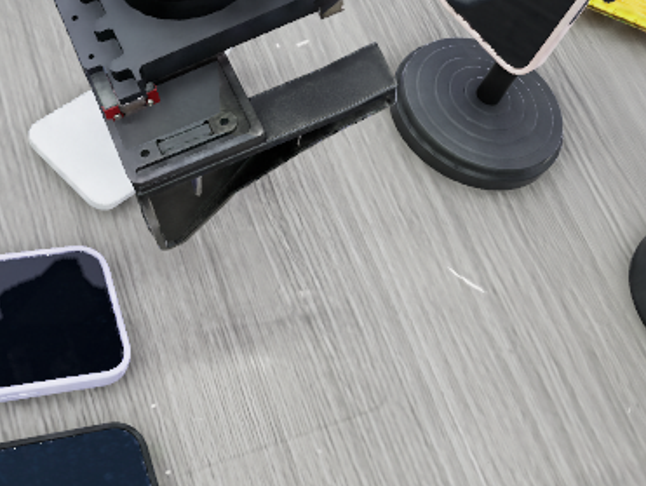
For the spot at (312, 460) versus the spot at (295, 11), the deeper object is the spot at (312, 460).
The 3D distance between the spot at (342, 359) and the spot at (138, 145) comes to 22.8 cm.
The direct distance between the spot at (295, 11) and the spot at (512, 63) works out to 24.0 cm.
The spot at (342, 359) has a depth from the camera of 55.8 cm.
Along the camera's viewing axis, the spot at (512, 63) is 58.6 cm out.
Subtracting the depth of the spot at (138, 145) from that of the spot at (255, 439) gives 15.0 cm.
